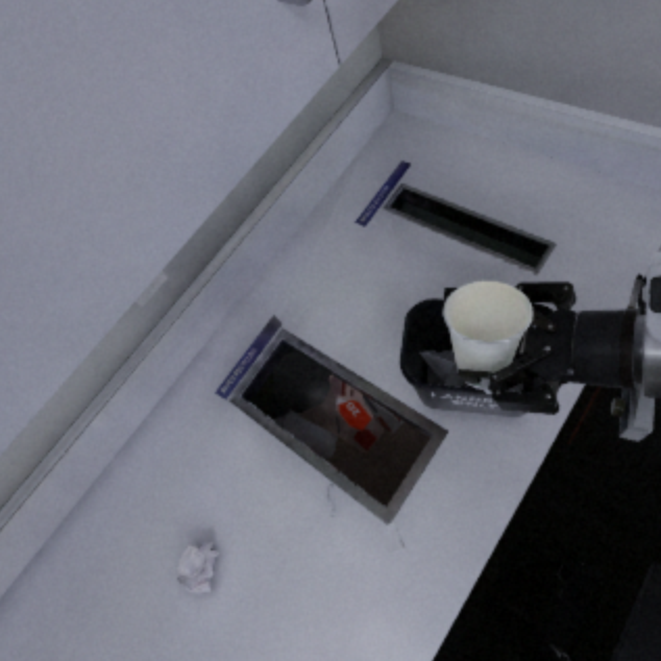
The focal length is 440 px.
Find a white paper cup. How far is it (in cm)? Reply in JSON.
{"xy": [472, 326], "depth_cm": 52.3}
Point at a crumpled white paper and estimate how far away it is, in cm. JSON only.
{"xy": [203, 561], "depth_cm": 64.5}
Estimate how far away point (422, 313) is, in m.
0.605
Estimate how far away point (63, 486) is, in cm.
71.3
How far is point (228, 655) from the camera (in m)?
0.611
